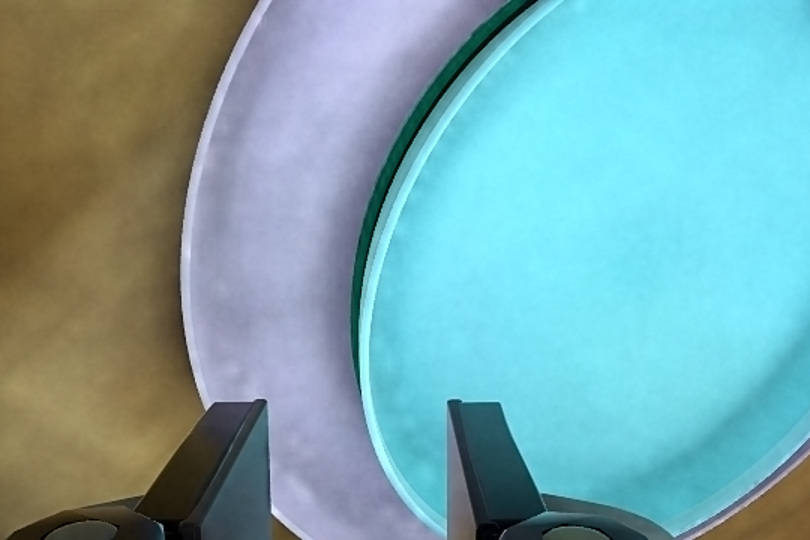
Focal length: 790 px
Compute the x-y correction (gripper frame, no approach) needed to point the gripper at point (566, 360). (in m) 0.053 m right, 0.014 m down
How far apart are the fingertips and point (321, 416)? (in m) 0.125 m
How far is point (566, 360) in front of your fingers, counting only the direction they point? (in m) 0.127 m
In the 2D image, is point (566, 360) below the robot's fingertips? no
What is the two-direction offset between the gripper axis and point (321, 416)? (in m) 0.018 m left, 0.029 m down
